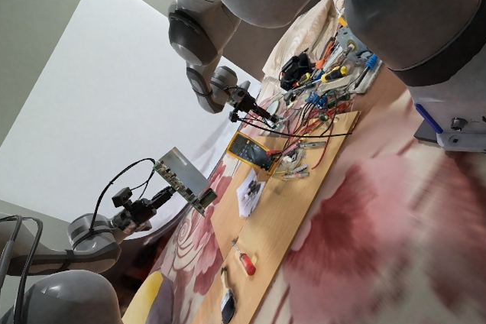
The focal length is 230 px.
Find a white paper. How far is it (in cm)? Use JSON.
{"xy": [245, 202], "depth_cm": 90.7}
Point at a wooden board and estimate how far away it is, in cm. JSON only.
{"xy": [291, 202], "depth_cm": 62.6}
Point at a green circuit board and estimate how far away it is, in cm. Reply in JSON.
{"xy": [183, 171], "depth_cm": 86.5}
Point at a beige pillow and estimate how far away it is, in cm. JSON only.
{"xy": [310, 24], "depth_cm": 103.5}
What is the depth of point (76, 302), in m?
0.26
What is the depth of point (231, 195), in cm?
111.2
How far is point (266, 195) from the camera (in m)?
0.79
